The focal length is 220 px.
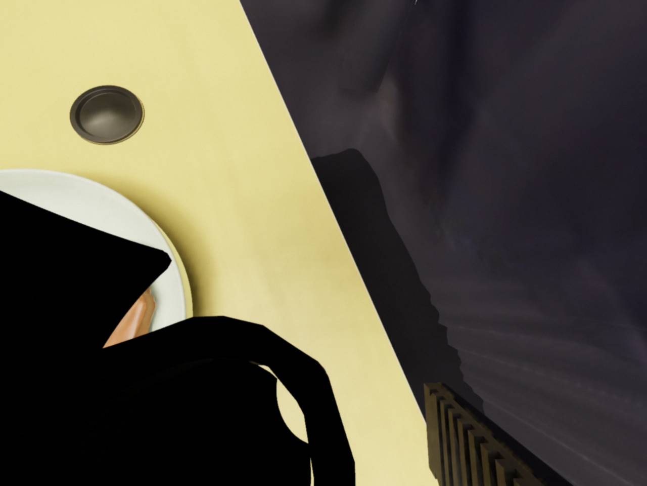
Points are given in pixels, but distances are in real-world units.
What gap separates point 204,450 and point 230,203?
0.184m

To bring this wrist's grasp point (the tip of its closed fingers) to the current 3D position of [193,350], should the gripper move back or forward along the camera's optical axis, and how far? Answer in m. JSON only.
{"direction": "back", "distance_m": 0.052}

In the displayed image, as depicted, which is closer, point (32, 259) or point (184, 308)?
point (32, 259)

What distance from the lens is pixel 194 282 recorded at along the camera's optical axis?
164 millimetres

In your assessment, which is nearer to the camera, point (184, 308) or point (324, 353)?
point (184, 308)

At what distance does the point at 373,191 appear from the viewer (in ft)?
3.296

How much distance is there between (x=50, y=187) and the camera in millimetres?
150

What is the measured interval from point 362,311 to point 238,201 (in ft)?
0.436

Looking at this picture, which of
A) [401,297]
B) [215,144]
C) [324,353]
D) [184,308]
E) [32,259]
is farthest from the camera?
[401,297]

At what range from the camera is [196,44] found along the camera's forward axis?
0.669 ft

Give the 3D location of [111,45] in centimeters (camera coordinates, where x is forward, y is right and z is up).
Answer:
(19.6, -18.8, 17.6)

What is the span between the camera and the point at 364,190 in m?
1.001

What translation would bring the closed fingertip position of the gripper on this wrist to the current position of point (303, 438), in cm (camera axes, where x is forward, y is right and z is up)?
(8.2, -0.7, -7.7)

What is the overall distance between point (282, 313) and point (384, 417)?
0.346ft

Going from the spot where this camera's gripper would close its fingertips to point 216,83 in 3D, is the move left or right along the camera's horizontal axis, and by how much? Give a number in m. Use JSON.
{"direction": "left", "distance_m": 0.090}

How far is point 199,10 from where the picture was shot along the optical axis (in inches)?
8.33

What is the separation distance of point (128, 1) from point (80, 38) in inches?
2.23

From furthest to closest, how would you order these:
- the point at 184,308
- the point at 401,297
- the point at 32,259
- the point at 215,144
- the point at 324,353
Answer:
the point at 401,297 > the point at 215,144 > the point at 324,353 > the point at 184,308 > the point at 32,259

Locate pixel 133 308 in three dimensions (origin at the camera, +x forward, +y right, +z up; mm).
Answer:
(141, -122, -42)

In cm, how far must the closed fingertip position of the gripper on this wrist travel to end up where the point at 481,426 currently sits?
4.9

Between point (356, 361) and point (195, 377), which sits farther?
point (356, 361)

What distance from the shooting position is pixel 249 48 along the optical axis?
0.209 meters

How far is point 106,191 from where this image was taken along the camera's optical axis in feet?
0.463

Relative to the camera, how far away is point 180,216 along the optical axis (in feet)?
0.567

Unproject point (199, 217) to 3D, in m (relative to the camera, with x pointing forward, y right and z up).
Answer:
(0.174, -0.098, 0.020)

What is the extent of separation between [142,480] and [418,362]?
1058 millimetres
